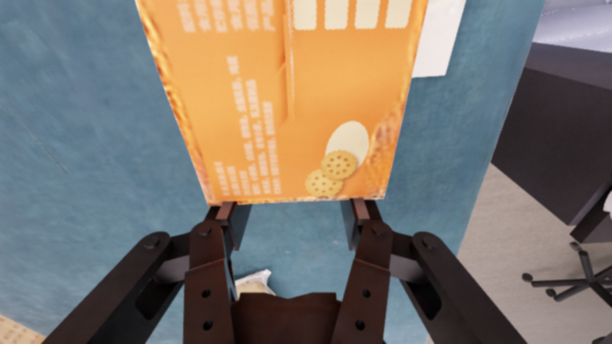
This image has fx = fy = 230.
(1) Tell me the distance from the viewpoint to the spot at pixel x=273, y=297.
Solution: 74 millimeters.
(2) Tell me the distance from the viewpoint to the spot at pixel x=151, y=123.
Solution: 186 millimeters.
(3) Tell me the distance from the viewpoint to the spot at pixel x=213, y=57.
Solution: 75 millimeters.
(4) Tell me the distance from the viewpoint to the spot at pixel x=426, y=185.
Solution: 224 millimeters.
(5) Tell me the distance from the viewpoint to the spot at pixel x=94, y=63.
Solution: 160 millimeters.
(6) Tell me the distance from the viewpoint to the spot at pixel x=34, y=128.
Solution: 188 millimeters.
